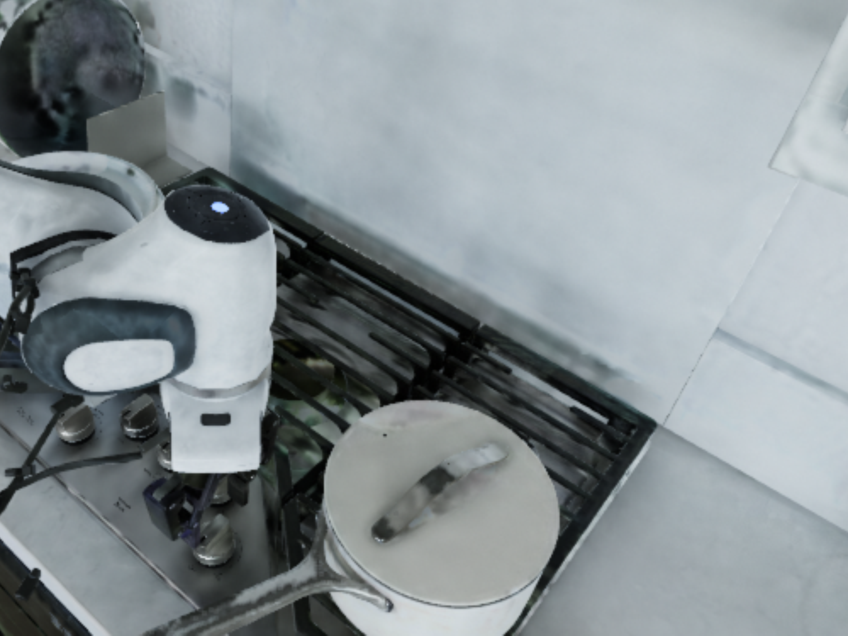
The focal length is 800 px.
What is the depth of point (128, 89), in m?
1.37
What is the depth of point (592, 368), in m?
1.03
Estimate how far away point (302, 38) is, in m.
1.10
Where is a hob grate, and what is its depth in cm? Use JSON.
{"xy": [414, 292], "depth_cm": 108.4}
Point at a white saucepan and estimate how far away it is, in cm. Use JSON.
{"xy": [248, 606], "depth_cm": 60.0}
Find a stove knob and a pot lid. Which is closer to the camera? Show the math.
Stove knob: pixel (219, 535), depth: about 77.5 cm
Pot lid: pixel (423, 506), depth: about 65.1 cm
Depths: 65.1 < 77.5
Closer to the camera: pot lid
